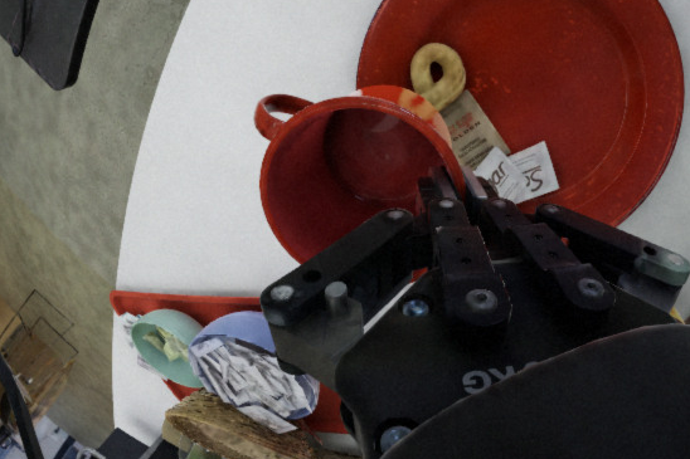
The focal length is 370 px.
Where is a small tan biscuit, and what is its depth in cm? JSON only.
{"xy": [433, 53], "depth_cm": 23.7}
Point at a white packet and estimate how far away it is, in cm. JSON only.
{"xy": [545, 180], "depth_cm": 27.6}
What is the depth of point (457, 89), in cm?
24.8
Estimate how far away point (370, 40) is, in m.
0.238
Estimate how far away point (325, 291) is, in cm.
8.5
